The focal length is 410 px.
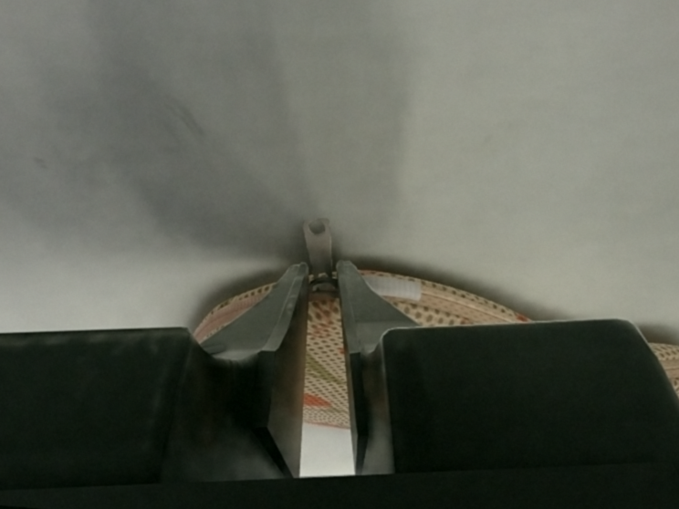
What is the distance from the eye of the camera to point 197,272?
0.162 meters

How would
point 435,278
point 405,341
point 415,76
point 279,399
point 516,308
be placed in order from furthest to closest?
point 516,308
point 435,278
point 415,76
point 279,399
point 405,341

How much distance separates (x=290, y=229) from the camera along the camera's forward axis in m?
0.141

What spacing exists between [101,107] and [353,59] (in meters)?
0.061

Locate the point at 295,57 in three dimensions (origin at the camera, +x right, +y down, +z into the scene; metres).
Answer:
(-0.010, -0.043, 0.090)

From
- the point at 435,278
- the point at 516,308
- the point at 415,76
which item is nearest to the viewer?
the point at 415,76

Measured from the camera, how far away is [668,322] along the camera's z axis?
220 millimetres

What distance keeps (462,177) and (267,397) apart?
8.8 centimetres

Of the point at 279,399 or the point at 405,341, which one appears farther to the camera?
the point at 279,399

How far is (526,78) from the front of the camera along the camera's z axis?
96mm

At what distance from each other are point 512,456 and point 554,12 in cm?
9.0

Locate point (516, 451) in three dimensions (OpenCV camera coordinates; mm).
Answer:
(13, 14, 29)

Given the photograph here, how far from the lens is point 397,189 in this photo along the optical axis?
0.126m

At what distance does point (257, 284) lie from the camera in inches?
6.74

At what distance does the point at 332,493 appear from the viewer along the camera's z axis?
0.090 feet

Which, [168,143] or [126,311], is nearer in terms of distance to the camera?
[168,143]

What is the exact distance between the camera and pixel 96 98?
3.79 inches

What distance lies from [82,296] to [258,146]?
0.119 m

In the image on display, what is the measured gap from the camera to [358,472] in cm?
10.1

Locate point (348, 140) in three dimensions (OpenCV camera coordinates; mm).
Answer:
(2, -30, 110)

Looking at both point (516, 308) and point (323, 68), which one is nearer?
point (323, 68)

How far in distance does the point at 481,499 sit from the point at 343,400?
183 mm

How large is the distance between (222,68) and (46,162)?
0.198ft
